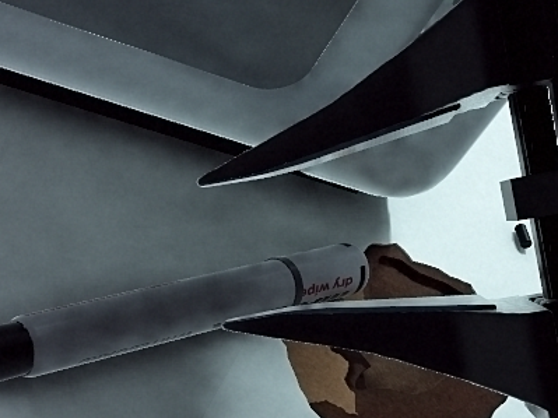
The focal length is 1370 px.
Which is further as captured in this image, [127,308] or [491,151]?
[491,151]

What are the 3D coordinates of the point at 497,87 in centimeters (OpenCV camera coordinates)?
(4.9, -2.7, 30.3)

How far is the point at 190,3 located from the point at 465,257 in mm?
149

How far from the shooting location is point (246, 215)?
43.2cm

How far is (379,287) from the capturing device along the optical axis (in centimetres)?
44.7

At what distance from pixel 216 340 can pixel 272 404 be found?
0.025 metres

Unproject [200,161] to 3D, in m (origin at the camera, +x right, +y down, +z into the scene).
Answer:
(-0.025, -0.015, 0.440)

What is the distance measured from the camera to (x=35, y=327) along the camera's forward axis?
1.100 ft

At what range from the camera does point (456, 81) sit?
1.006ft

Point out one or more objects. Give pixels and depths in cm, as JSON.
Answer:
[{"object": "marker pen", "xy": [209, 304], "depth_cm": 37.2}]

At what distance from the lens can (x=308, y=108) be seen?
41.5cm

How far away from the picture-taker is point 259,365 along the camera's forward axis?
15.27 inches

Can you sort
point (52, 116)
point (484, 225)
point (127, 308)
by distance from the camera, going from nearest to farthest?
1. point (127, 308)
2. point (52, 116)
3. point (484, 225)

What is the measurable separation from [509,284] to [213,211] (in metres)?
0.117

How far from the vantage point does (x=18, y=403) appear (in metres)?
0.338

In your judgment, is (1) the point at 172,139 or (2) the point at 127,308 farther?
(1) the point at 172,139

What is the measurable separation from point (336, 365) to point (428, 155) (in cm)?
7.5

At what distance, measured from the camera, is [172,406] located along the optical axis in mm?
361
